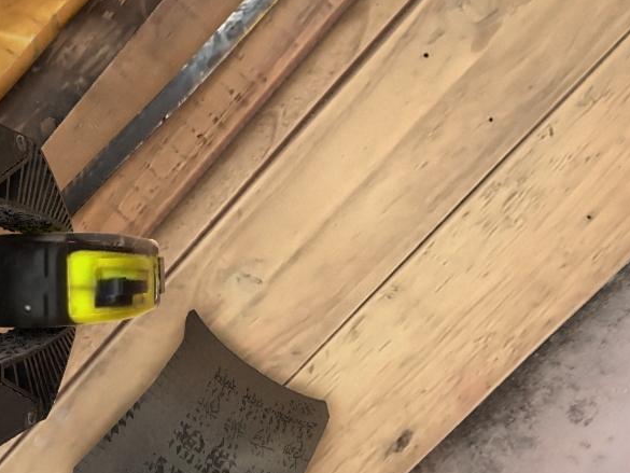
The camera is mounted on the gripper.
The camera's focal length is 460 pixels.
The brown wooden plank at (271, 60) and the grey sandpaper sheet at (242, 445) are 9.0 in apart.
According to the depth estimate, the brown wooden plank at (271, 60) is 10.5 in from the camera.
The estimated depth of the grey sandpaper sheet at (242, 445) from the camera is 10.7 in.
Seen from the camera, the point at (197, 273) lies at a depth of 10.9 in.
